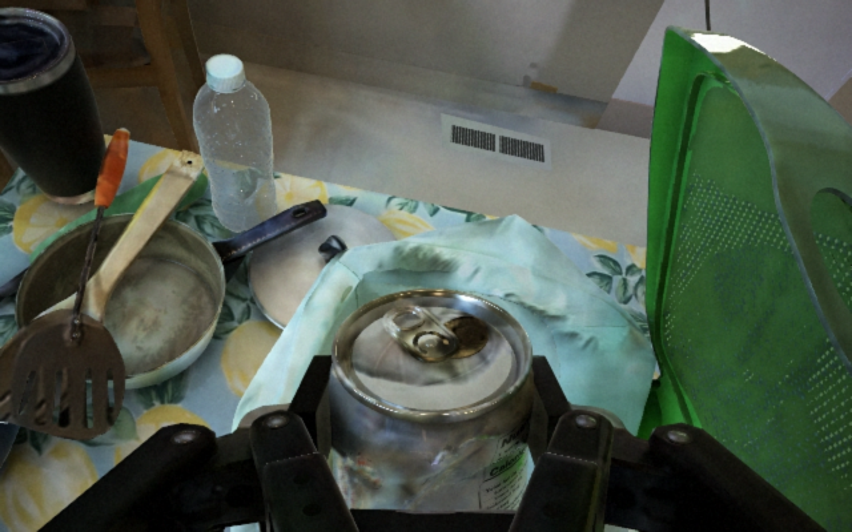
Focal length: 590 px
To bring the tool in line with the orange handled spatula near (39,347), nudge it left.
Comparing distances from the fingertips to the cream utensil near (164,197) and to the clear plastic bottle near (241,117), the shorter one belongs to the clear plastic bottle.
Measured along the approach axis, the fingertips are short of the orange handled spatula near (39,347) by 24.7 centimeters.
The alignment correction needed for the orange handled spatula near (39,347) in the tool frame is 29.4 centimeters left and 9.4 centimeters down.
